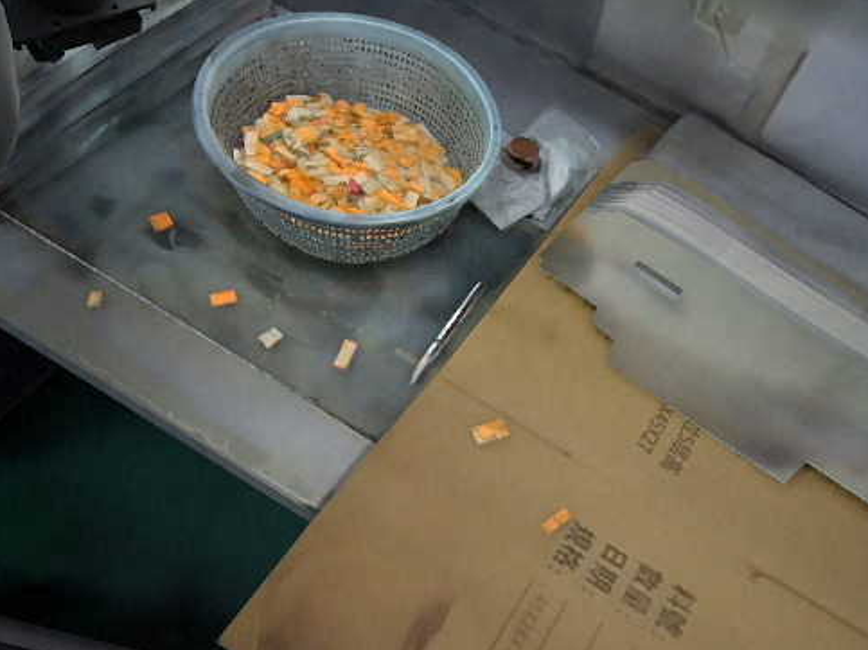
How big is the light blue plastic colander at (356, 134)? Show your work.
Physical size ≈ 26.0 cm
Edges: (248, 26), (447, 225)
Apparent size = sqrt((447 - 248)^2 + (225 - 26)^2) = 281 px
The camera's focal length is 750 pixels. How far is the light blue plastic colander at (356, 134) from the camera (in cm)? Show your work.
Distance = focal length * physical size / apparent size = 750 * 26.0 / 281 = 69.4 cm
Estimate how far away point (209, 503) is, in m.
1.374
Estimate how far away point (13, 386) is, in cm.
128.7
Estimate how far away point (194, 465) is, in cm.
140.4
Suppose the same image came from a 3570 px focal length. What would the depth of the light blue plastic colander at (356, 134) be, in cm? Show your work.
Distance = focal length * physical size / apparent size = 3570 * 26.0 / 281 = 330.3 cm
